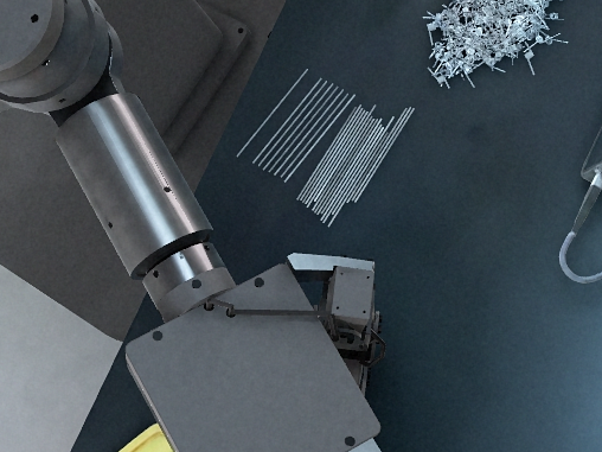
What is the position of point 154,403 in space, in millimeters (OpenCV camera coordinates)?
(-73, 88, 673)

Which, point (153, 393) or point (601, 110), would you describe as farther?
point (601, 110)

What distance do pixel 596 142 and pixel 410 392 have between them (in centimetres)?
18.8

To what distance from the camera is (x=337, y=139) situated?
0.876m

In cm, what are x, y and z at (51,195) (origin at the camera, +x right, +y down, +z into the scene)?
(-26.2, -3.2, 142.0)

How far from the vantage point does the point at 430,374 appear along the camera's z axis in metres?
0.812

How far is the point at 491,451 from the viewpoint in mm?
788

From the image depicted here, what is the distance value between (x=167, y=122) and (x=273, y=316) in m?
0.718

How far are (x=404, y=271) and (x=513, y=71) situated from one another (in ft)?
0.480

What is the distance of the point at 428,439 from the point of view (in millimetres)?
801

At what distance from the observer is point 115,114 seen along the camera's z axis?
71.1 centimetres

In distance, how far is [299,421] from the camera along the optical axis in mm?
677

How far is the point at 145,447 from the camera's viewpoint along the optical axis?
2.786ft

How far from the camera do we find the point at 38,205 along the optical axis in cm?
142.1

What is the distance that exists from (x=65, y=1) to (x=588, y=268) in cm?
34.8

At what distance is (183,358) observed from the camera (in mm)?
681

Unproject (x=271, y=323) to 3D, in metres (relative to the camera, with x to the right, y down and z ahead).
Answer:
(-0.015, 0.050, 0.691)

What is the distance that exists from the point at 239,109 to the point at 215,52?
502 millimetres

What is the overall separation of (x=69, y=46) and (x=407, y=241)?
26.8 centimetres
